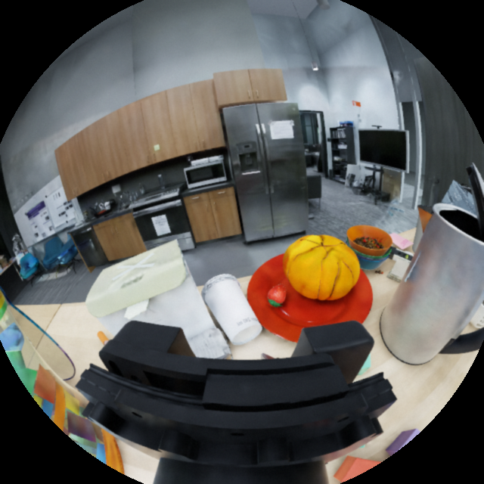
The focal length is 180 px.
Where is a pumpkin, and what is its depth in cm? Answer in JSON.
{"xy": [327, 257], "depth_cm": 27.3}
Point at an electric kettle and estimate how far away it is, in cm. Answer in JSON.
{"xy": [412, 324], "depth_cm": 14.7}
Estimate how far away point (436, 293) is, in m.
0.114
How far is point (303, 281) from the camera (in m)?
0.286
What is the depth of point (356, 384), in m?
0.027
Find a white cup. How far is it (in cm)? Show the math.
Position in the image: (231, 299)
Edge pixels: (215, 317), (247, 301)
Span in pixels = sqrt((247 - 215)**2 + (317 - 301)**2) = 36 px
Actual span ~ 6.1 cm
Depth = focal length * actual span / span in pixels = 180 * 6.1 / 36 = 30.5 cm
